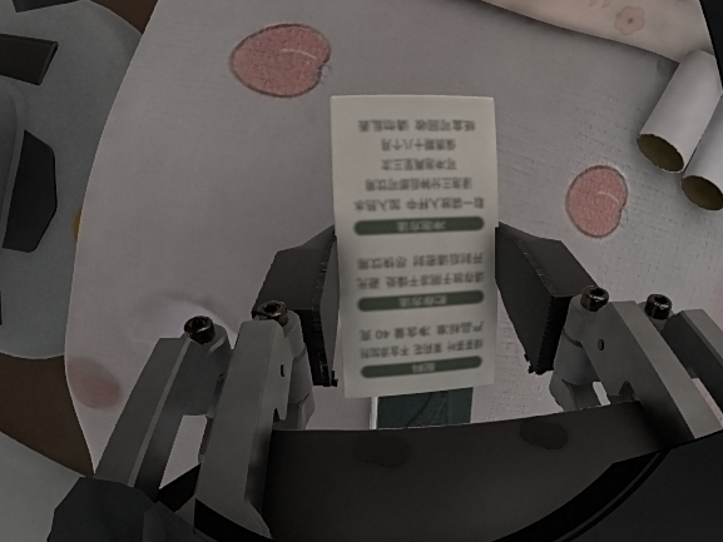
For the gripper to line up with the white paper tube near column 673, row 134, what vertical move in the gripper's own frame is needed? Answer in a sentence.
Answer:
Viewed through the wrist-mounted camera, the white paper tube near column 673, row 134 is displaced vertically from the gripper's boresight by 0.9 inches up.
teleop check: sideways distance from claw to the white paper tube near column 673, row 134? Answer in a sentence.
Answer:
Measured left/right from the fingertips, the white paper tube near column 673, row 134 sits 7.9 inches to the right.
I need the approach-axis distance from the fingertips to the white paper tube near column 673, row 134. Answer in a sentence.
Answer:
The along-axis distance from the fingertips to the white paper tube near column 673, row 134 works out to 5.0 inches.
